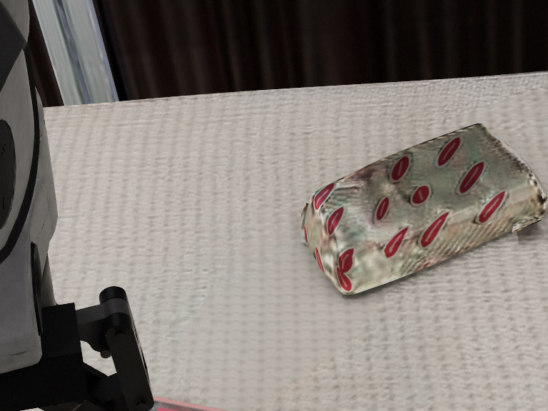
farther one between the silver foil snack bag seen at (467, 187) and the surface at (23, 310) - The silver foil snack bag seen at (467, 187).
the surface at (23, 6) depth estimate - 15.8 in.
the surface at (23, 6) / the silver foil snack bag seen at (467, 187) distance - 17.8 in.
